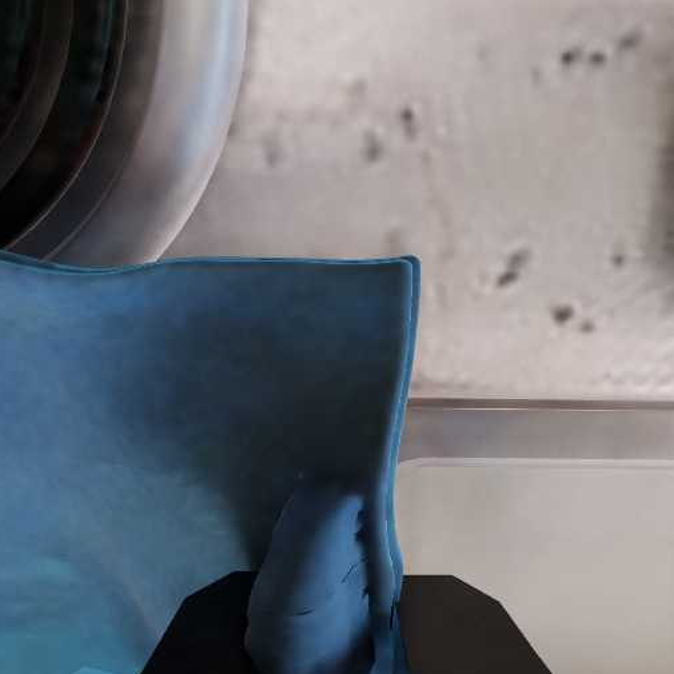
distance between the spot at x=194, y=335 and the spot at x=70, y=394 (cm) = 2
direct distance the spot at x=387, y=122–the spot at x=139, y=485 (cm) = 7
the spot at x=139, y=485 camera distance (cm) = 9
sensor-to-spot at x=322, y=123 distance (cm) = 11
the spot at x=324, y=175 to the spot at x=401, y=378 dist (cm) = 5
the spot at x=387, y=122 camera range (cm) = 11
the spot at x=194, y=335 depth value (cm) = 8
